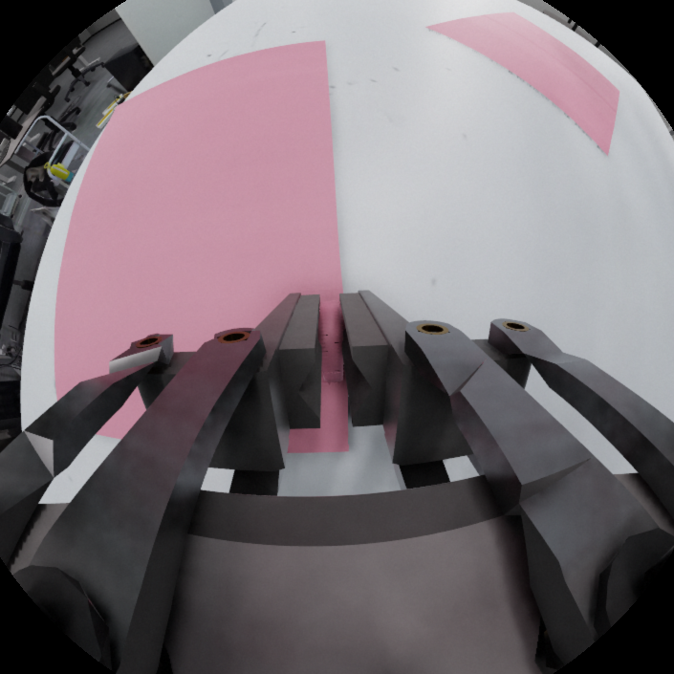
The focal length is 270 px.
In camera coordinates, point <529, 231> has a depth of 11.9 centimetres.
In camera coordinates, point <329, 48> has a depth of 13.3 centimetres.
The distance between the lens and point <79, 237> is 12.8 centimetres.
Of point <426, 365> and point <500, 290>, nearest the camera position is point <426, 365>.
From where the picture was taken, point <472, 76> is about 12.8 centimetres away.
